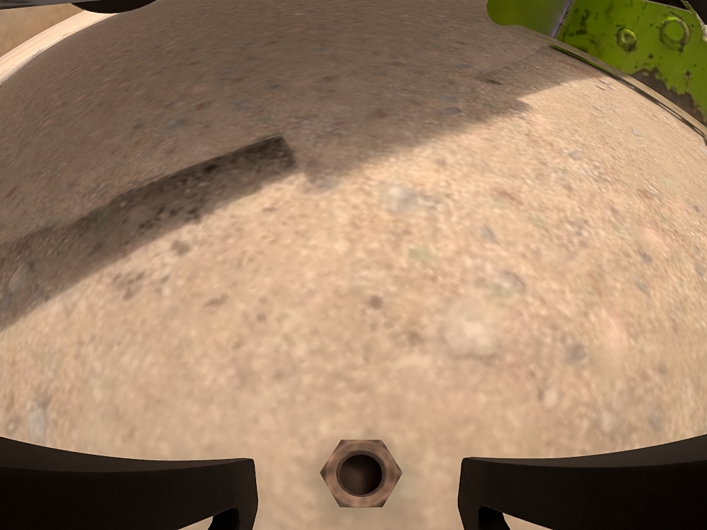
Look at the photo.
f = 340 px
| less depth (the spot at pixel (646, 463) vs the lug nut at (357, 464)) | spot at pixel (646, 463) |
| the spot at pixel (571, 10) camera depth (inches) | 13.3 |
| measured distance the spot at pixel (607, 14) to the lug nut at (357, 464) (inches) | 23.2 |
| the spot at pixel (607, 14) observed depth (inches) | 11.8 |
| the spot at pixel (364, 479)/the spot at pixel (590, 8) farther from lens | spot at pixel (590, 8) |
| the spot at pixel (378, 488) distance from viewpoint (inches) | 2.9 |
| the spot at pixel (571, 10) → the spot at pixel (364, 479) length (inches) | 23.7 |
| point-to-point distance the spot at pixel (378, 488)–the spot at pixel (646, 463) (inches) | 2.7 |
